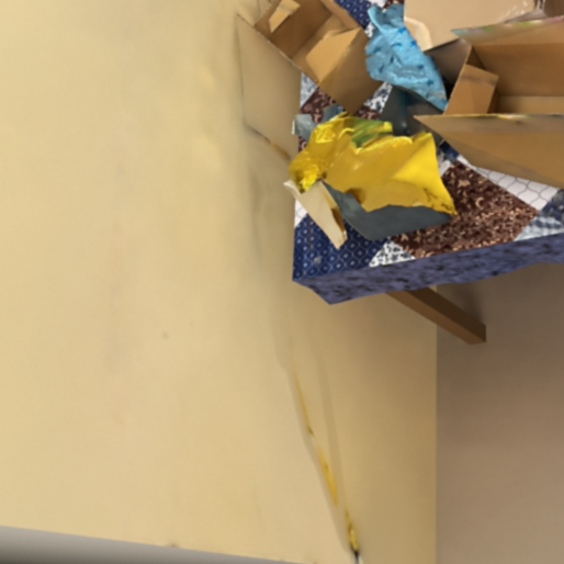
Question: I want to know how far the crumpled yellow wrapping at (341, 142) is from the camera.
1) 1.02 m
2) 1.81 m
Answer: 2

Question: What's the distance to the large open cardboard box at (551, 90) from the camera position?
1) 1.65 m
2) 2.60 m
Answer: 1

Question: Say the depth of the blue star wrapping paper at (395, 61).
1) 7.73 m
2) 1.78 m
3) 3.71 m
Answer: 2

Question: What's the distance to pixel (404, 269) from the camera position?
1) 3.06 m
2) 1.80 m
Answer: 2

